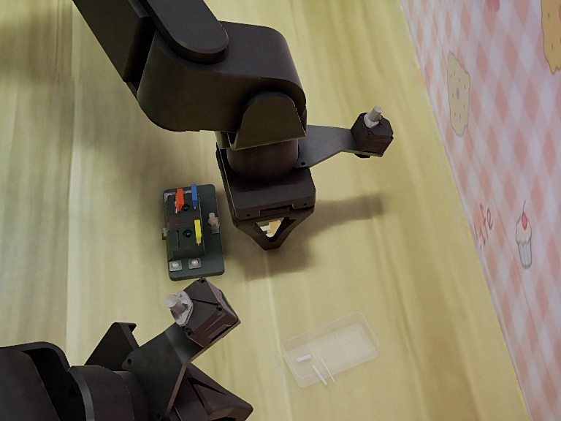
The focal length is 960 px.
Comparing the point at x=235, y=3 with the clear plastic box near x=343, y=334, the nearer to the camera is the clear plastic box near x=343, y=334.
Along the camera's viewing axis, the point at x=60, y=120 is 94.6 centimeters out.
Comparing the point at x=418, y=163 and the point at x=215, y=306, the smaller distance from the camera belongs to the point at x=215, y=306.
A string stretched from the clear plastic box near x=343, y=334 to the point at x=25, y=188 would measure 33.1 centimeters.
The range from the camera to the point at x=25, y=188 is 89.3 centimeters.
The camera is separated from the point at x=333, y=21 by 102.3 centimeters.
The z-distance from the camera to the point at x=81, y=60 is 100.0 centimeters.
